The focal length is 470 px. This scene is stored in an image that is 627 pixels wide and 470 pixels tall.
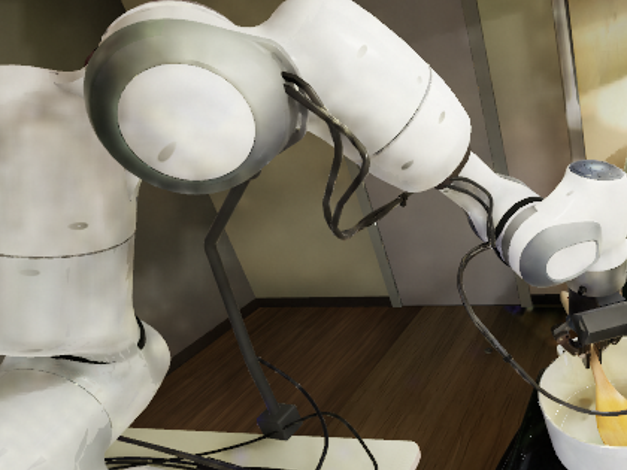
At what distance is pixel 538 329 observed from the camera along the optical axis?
2447 millimetres

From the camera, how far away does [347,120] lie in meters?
0.39

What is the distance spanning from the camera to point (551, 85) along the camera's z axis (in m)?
2.15

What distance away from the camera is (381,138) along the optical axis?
39.7cm

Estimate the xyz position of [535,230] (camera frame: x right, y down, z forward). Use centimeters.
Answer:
(25.2, -0.6, 49.4)

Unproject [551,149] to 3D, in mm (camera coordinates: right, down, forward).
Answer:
(1247, -460, 2260)

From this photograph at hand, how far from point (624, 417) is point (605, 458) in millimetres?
108

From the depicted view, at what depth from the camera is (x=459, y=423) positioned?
2.05 m

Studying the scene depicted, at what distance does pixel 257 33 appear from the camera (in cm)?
38.5

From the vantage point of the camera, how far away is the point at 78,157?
0.39 metres

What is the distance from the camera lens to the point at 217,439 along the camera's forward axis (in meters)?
1.05

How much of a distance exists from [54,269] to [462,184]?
1.259 feet

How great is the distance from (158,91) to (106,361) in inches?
11.15

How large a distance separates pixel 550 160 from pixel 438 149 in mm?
2225

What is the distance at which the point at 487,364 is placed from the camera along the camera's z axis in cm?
234.7

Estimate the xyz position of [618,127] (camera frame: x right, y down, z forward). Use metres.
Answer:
(0.917, -0.338, 1.236)
